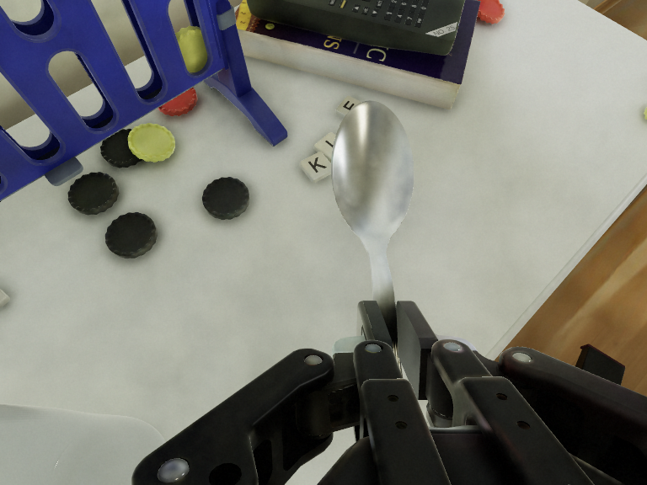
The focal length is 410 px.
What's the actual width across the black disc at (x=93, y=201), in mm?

32 millimetres

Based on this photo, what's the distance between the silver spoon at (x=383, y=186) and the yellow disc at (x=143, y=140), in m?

0.193 metres

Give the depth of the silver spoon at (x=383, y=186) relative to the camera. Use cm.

20.2 centimetres

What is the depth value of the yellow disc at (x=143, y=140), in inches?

11.7 inches

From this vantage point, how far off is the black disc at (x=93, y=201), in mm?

281 millimetres

